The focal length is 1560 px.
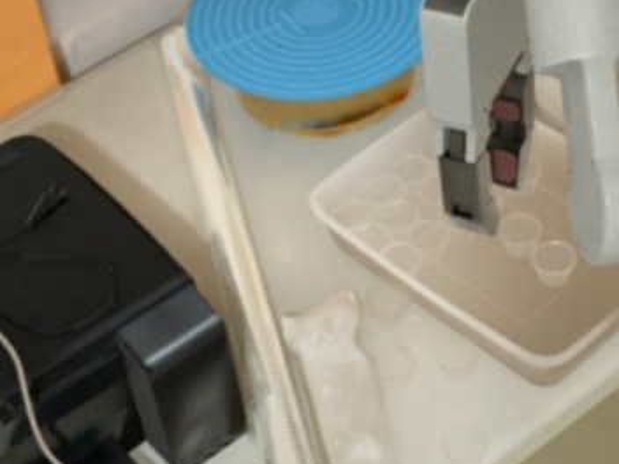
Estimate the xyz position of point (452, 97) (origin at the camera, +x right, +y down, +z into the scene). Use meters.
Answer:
(0.113, -0.107, 1.238)

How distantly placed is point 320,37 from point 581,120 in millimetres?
705

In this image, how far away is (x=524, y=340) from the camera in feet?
5.063

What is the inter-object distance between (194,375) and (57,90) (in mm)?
586

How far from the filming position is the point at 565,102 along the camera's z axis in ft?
3.618

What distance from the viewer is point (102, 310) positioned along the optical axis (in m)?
1.387

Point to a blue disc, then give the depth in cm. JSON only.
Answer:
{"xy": [343, 44], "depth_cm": 173.2}

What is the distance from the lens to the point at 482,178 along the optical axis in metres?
1.322

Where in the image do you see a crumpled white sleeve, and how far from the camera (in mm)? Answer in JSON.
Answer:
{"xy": [340, 317], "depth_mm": 1559}

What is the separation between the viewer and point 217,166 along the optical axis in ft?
5.594

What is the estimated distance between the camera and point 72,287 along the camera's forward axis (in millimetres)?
1417

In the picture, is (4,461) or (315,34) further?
(315,34)

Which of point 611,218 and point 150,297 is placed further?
point 150,297

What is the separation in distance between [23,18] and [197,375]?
571 mm

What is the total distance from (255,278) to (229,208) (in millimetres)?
104

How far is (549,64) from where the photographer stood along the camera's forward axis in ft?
3.495

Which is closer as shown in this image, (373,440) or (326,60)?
(373,440)

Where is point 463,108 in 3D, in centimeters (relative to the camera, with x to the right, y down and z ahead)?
(12.2, -9.8, 124.1)

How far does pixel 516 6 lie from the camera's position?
1.275 metres
